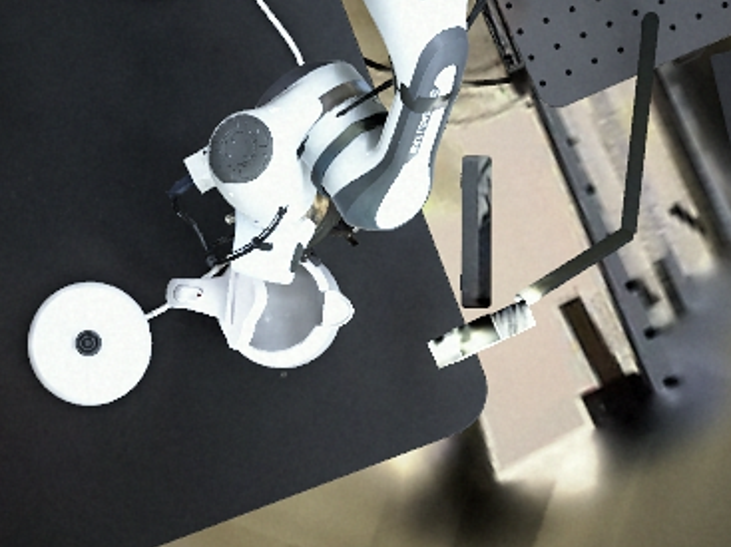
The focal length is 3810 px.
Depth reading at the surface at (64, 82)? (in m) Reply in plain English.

The surface at (64, 82) lies at roughly 4.24 metres from the camera.

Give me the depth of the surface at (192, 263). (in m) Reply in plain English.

Seen from the camera, the surface at (192, 263) lies at a depth of 4.23 metres.

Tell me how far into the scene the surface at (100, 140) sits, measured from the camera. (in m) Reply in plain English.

The surface at (100, 140) is at a depth of 4.23 metres.

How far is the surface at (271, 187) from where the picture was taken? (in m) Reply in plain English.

The range from the camera to the surface at (271, 187) is 3.70 metres.

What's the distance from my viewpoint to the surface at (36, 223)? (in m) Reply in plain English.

The distance from the camera to the surface at (36, 223) is 4.23 metres.

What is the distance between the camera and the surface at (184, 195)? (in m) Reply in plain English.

The range from the camera to the surface at (184, 195) is 4.23 metres.

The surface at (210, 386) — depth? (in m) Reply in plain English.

The depth of the surface at (210, 386) is 4.22 metres.

